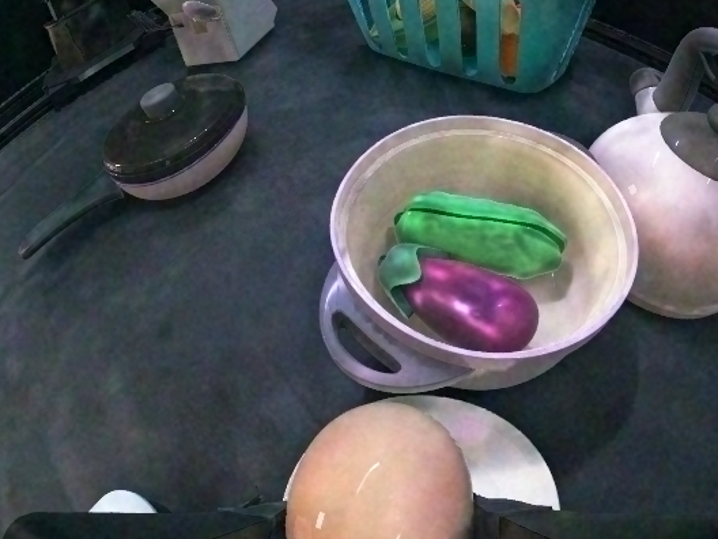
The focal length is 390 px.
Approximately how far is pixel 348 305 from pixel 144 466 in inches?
5.12

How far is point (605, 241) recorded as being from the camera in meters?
0.140

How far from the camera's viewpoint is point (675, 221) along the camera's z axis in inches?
5.01

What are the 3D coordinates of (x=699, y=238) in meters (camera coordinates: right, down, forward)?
(0.143, -0.009, 0.122)

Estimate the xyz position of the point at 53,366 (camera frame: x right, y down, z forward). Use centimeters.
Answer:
(-18.7, 6.3, 18.7)

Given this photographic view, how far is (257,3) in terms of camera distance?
1.155ft

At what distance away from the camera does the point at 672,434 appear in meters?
0.125

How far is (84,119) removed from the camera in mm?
359

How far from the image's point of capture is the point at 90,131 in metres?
0.337

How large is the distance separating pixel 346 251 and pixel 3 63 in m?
0.762

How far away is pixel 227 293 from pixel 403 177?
0.356ft

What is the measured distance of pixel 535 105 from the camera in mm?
260

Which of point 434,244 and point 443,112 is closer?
point 434,244

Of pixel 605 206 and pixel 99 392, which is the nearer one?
pixel 605 206

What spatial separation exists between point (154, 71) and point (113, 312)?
0.339 meters

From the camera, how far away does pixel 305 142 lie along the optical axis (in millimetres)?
264

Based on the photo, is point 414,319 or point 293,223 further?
point 293,223
